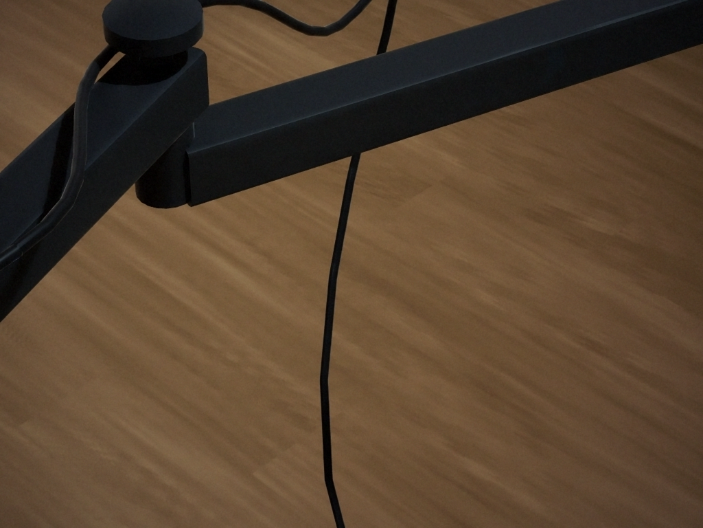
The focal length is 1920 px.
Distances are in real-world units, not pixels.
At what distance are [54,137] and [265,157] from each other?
8.2 centimetres

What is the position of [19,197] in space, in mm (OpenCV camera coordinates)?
(-91, -18, 528)

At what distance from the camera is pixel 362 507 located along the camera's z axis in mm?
2267

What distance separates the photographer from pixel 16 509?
2269 millimetres

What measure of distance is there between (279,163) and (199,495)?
1.707m

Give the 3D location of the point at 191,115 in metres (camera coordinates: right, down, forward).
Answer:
(-0.049, -0.045, 0.587)

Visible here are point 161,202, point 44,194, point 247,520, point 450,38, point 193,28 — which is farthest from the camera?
point 247,520

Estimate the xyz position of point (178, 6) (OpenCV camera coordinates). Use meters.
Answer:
(-0.051, -0.076, 0.569)

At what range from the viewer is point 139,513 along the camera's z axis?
226.2 cm

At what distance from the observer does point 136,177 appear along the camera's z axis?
1.859 ft

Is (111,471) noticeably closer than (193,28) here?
No

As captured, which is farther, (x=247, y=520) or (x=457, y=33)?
(x=247, y=520)

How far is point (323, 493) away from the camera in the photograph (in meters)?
2.284

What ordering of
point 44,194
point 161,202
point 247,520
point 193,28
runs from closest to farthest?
point 44,194, point 193,28, point 161,202, point 247,520

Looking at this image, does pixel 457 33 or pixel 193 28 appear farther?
pixel 457 33

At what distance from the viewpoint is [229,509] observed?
2.265 m

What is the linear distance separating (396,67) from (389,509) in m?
1.672

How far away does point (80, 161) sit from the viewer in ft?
1.680

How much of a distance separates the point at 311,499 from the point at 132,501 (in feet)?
0.694

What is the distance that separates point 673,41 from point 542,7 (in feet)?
0.164

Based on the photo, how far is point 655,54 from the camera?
670mm

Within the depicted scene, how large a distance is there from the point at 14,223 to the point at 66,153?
0.108ft

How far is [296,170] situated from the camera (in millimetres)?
618
